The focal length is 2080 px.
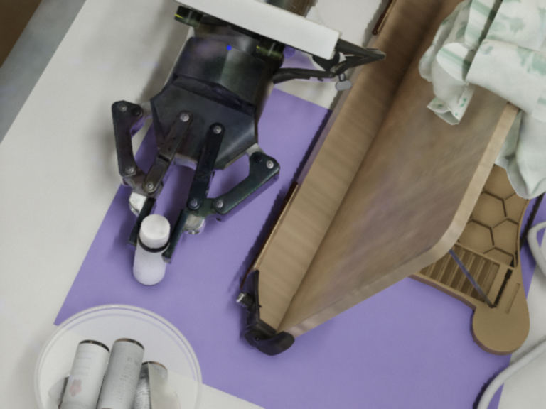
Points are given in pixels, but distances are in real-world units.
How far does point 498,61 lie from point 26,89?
441mm

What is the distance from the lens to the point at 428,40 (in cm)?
164.5

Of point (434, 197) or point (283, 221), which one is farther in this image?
point (283, 221)

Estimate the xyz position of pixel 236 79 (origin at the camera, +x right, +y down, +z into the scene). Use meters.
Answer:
(-0.027, -0.091, 1.519)

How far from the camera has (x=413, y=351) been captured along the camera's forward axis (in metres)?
1.560

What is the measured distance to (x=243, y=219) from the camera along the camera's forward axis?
159.4 cm

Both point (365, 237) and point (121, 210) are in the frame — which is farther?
point (121, 210)

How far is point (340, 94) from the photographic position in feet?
5.443

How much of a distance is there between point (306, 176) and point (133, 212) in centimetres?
13.5

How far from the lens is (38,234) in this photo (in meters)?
1.567

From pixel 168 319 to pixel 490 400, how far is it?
9.69 inches

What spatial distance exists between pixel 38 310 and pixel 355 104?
0.295 m

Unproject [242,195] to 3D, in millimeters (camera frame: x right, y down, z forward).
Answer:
(-22, -7, 1519)

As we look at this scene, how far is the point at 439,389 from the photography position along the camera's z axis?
154.7cm

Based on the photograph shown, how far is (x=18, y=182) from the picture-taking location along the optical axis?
1.585m

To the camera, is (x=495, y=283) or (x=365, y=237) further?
(x=495, y=283)

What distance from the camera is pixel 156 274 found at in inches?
60.56
